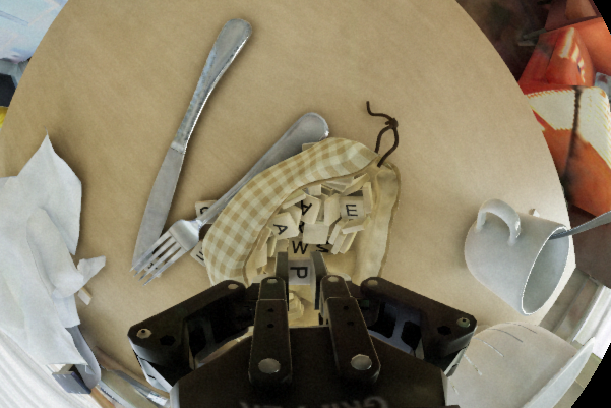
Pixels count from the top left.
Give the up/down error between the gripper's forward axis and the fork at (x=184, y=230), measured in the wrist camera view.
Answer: up: 7 mm
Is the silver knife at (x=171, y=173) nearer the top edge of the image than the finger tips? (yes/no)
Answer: yes
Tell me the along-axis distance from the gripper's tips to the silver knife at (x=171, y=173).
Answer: 43 mm
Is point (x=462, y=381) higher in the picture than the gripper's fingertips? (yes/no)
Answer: no
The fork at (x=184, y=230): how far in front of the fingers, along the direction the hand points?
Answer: 45 mm
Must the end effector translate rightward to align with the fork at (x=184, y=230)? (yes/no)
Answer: no
